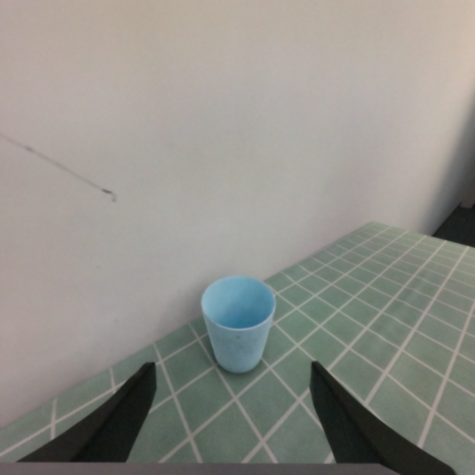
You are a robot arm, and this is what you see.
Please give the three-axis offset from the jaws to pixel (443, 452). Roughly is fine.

It's 0.17 m right, 0.09 m down and 0.01 m forward.

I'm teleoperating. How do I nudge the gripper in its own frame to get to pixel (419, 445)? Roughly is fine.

The move is 0.15 m right, 0.08 m down and 0.02 m forward.

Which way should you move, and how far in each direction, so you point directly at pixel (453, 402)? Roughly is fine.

Just 0.21 m right and 0.08 m down.

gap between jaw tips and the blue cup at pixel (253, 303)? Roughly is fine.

0.11 m from the fingertips.

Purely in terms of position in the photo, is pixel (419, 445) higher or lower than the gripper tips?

In the photo, pixel (419, 445) appears lower than the gripper tips.

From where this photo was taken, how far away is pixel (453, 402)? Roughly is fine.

Maybe 0.19 m.

